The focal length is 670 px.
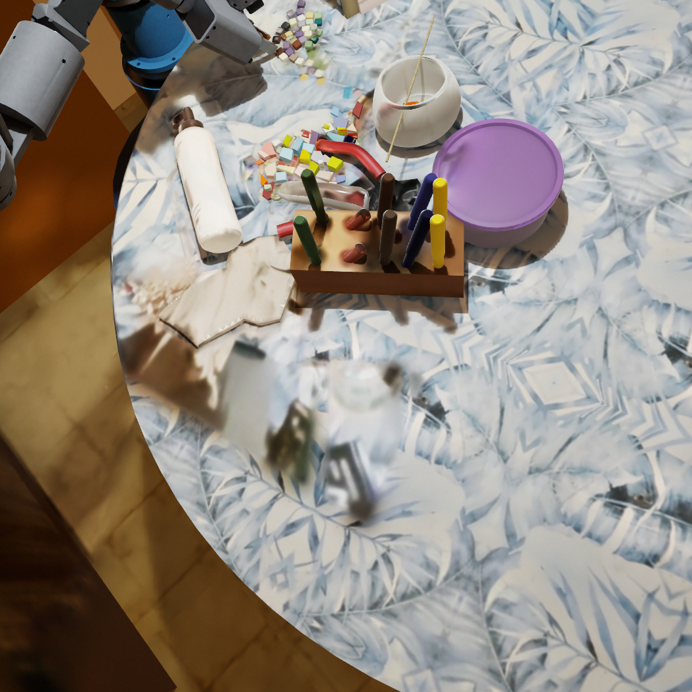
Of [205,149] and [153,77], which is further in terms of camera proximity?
[153,77]

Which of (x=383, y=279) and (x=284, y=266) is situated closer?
(x=383, y=279)

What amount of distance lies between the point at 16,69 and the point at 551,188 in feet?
1.90

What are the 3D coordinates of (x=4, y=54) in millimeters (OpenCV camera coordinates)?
(-335, -287, 640)

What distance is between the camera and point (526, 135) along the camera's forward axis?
79.7cm

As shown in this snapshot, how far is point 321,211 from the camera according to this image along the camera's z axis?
2.529 feet

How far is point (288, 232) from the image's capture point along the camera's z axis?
85.5 centimetres

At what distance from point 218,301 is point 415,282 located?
0.822ft

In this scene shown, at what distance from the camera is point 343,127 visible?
914 mm

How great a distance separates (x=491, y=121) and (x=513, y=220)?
138 millimetres

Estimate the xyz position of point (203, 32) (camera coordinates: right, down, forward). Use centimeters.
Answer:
(-17.9, -39.4, 82.2)

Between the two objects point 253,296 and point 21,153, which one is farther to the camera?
point 253,296

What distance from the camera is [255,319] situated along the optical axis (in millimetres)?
836

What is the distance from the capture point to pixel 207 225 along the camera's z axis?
837mm

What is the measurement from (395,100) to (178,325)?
41.6 centimetres

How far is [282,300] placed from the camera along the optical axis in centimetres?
83.9

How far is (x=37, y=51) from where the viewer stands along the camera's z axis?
639mm
